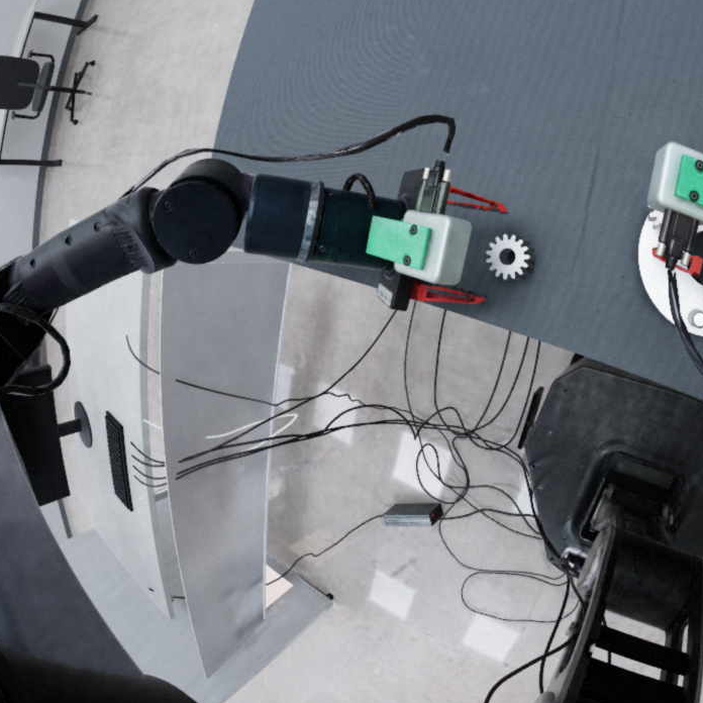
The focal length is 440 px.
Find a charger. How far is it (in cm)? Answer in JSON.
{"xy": [396, 516], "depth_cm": 155.5}
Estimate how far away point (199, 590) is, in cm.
117.8
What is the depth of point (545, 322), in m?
0.401
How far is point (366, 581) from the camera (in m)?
1.833
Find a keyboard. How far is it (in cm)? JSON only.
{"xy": [114, 439], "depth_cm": 122.6}
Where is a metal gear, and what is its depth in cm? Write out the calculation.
Position in the image: (511, 244)
Opposite edges: (511, 235), (511, 279)
Size in pixels = 279 - 235 = 44 px
Actual size ≈ 4.0 cm
Depth = focal length · actual size / size in pixels = 440 · 4.0 / 44 = 40.0 cm
